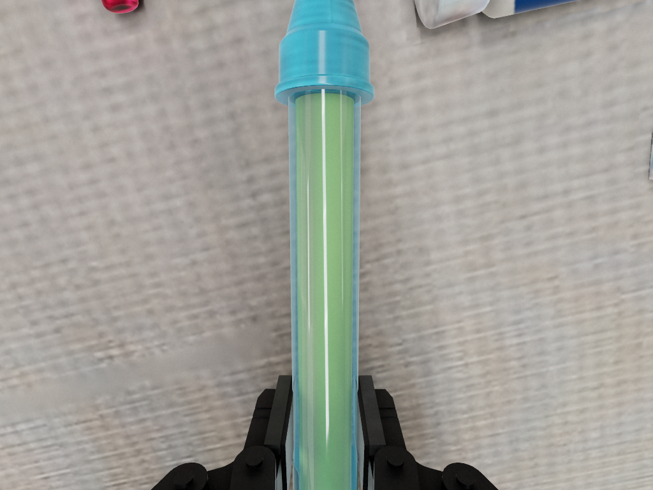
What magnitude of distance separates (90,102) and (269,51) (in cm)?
9.2

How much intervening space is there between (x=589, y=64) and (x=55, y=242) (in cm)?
29.0

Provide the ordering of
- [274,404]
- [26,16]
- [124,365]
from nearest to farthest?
[274,404] < [26,16] < [124,365]

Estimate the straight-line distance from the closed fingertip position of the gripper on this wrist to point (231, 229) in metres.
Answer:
0.10

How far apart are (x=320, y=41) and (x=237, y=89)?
8.6cm

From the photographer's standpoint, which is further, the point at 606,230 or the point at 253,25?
the point at 606,230

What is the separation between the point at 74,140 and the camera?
192 millimetres

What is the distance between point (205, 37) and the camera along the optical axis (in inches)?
7.02

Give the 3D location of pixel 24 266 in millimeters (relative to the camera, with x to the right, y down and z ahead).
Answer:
(-169, 12, 212)

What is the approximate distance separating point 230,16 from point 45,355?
220mm

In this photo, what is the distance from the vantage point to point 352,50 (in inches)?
4.51

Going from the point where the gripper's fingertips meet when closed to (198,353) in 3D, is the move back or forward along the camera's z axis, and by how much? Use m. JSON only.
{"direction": "forward", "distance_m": 0.081}

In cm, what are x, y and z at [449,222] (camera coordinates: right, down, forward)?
(6.7, -1.2, 20.5)

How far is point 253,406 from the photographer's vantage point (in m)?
0.24

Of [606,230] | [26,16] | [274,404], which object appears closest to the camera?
[274,404]

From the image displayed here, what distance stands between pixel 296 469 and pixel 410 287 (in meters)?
0.11

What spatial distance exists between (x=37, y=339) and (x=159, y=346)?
72 millimetres

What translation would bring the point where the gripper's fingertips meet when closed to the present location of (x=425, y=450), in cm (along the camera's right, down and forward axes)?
(6.6, 7.4, 10.4)

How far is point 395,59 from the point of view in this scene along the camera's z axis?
181mm

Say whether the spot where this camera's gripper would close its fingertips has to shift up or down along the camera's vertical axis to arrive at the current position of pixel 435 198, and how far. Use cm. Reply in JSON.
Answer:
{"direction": "up", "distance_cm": 8.8}

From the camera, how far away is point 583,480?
0.850 ft

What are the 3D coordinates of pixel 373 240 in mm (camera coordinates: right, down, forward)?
(26, -2, 208)

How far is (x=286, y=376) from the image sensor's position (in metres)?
0.15

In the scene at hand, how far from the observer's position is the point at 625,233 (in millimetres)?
207

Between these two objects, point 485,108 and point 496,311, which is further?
point 496,311

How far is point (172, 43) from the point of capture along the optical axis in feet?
0.59

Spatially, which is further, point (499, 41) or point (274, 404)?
point (499, 41)
